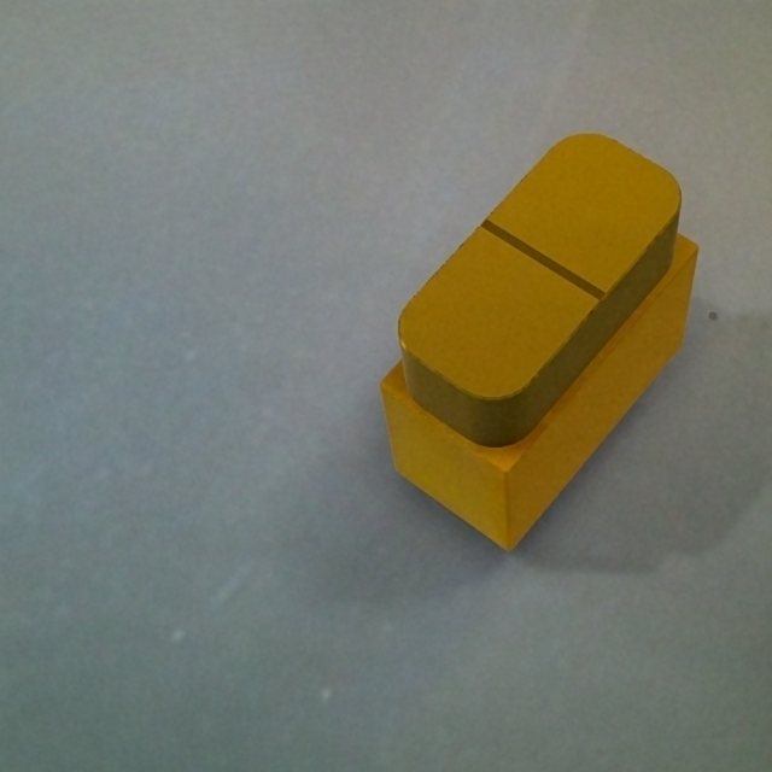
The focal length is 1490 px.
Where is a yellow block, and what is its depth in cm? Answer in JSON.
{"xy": [532, 308], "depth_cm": 26.5}
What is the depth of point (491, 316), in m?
0.27
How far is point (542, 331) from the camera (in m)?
0.26
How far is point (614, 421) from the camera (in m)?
0.31
